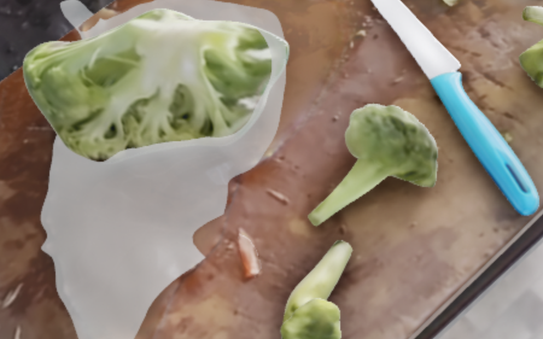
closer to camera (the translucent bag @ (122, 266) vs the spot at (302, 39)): the translucent bag @ (122, 266)
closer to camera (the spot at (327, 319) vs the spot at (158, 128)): the spot at (327, 319)
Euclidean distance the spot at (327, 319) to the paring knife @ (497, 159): 0.135 metres
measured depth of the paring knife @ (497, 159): 0.419 metres
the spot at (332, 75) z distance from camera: 0.463 metres
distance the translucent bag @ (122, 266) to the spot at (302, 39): 0.178 metres
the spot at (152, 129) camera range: 0.430 metres
